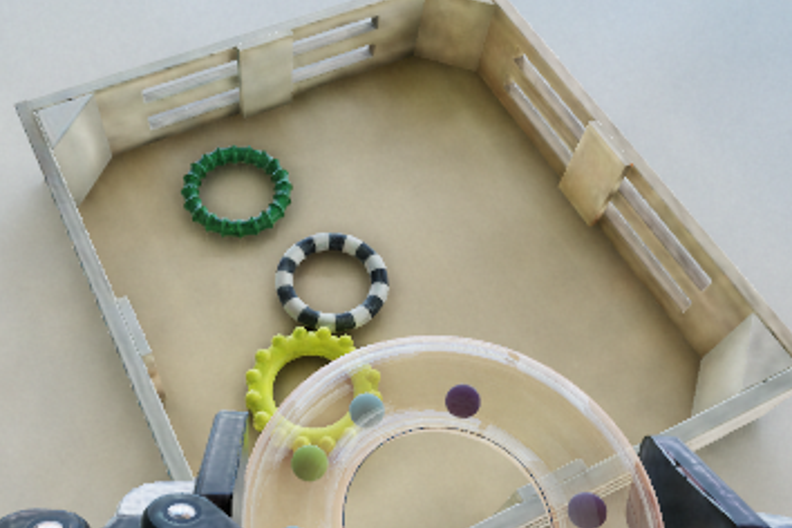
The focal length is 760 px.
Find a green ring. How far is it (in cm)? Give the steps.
Location: (198, 215)
Edges: (183, 184), (290, 198)
Size in pixels = √((290 − 183)² + (198 − 184)²) = 108 px
Physical size ≈ 6.0 cm
Distance = focal length × physical size ÷ size in pixels = 760 × 6.0 ÷ 108 = 42.2 cm
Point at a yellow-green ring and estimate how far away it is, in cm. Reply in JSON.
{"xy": [323, 345], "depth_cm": 38.3}
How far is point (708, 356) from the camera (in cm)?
38.9
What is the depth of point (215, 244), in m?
0.420
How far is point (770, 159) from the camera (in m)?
0.465
